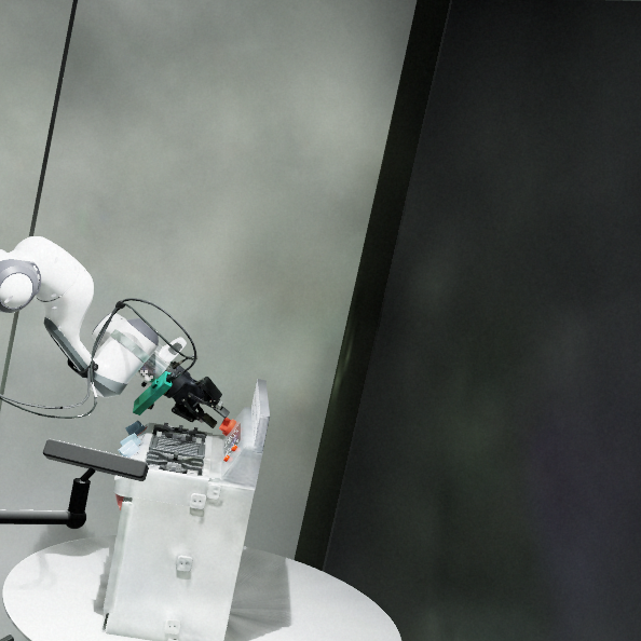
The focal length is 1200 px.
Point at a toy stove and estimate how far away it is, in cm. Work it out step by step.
Pixel: (201, 532)
Edges: (114, 492), (249, 519)
Apparent size = √((249 - 114)² + (519 - 492)²) = 138 px
Real size ≈ 28.3 cm
Depth = focal length × real size / apparent size = 1200 × 28.3 / 138 = 246.1 cm
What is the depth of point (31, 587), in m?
2.673
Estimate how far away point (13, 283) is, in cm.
228.5
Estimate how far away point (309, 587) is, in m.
3.032
